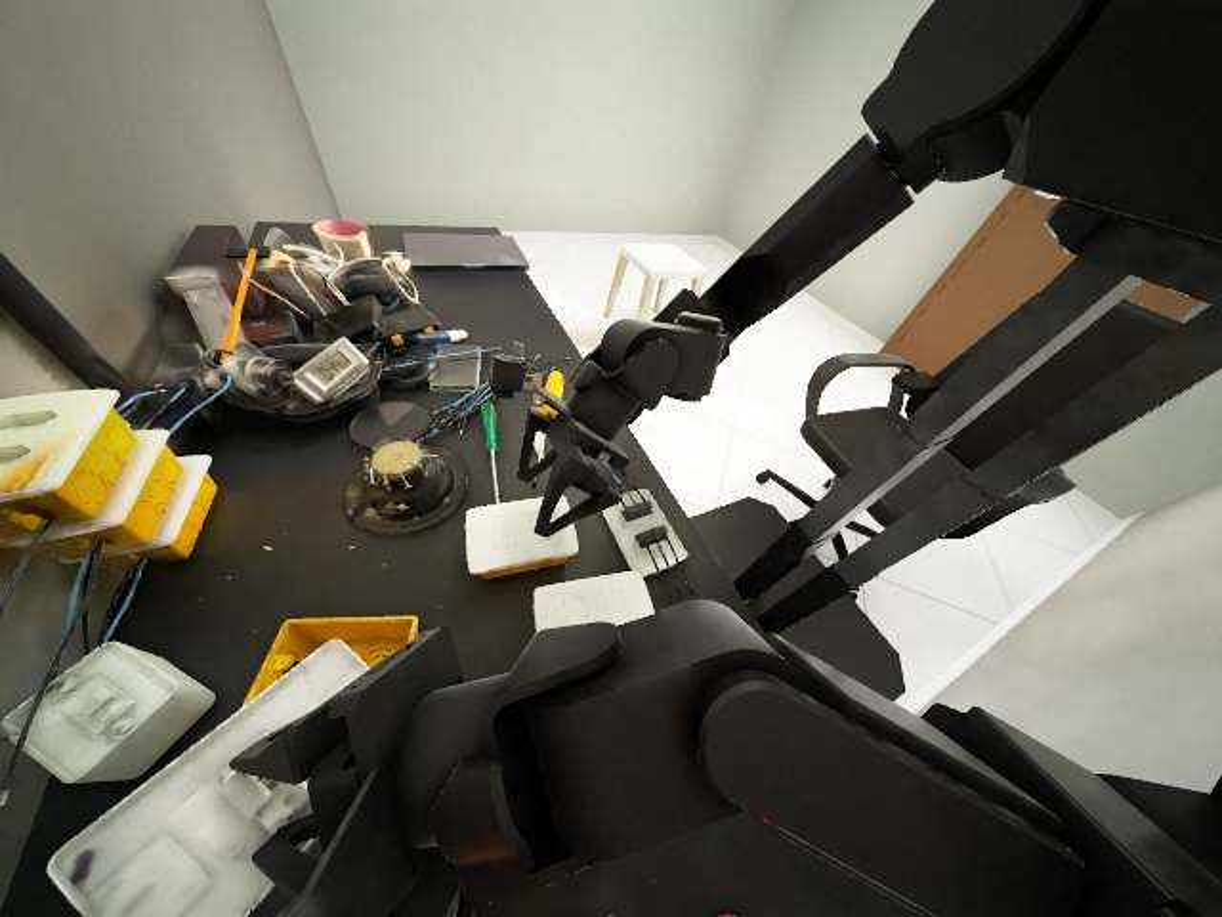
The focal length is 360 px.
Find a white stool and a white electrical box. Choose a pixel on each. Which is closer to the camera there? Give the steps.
White stool: pixel (648, 258), depth ≈ 194.4 cm
White electrical box: pixel (77, 730), depth ≈ 25.5 cm
Comparison: 25.5 < 194.4
Answer: white electrical box
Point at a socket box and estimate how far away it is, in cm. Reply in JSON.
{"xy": [75, 425], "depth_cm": 28.6}
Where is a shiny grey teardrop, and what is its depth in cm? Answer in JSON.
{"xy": [262, 379], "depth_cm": 45.6}
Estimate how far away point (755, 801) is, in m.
0.122
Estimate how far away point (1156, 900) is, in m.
0.117
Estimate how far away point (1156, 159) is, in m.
0.225
